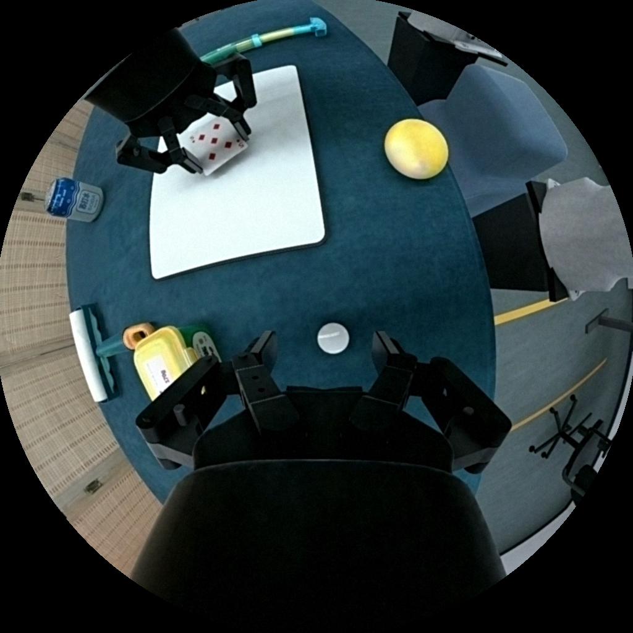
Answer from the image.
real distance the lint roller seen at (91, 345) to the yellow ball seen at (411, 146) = 0.489 m.
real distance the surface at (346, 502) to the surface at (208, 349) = 0.219 m.
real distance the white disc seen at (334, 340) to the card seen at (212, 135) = 0.275 m.
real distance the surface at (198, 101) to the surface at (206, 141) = 0.101 m.
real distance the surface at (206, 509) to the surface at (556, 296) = 0.382 m.
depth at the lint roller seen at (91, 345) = 0.223 m.
